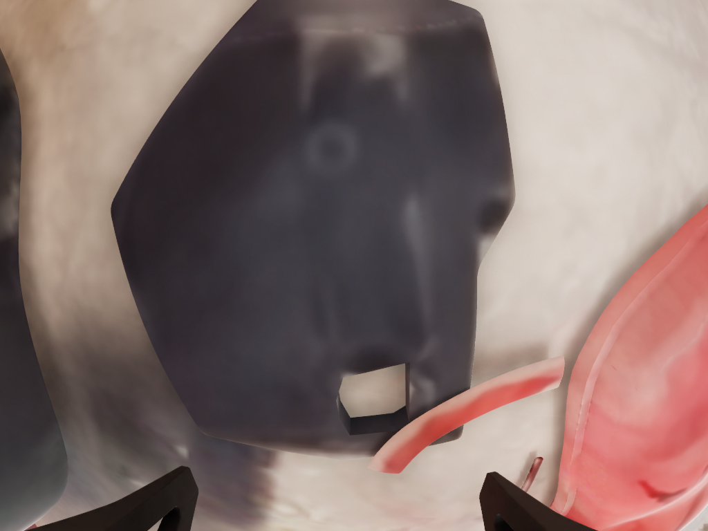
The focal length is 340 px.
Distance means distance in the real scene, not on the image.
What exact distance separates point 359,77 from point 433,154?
0.084ft

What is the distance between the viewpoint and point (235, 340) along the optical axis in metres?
0.090

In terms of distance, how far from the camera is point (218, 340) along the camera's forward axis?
0.089m

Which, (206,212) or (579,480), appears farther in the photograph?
(579,480)

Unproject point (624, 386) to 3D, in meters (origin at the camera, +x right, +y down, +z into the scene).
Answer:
(0.092, 0.041, 0.083)

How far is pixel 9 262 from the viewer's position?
80 millimetres

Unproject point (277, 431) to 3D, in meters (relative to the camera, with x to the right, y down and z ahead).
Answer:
(-0.025, 0.055, 0.101)

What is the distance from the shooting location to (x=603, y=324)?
0.095 metres

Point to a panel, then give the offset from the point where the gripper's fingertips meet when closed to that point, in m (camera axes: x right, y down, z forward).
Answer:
[283, 263], offset (-0.012, -0.075, -0.008)

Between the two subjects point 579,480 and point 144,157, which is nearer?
point 144,157

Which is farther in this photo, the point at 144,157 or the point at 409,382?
the point at 409,382

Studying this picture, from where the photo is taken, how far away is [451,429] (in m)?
0.098

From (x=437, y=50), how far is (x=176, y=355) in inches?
4.36

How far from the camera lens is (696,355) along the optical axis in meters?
0.070

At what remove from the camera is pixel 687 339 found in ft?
0.234

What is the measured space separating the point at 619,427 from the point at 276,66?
0.155 meters

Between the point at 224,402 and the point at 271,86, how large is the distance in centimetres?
9.3

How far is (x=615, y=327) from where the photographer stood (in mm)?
91
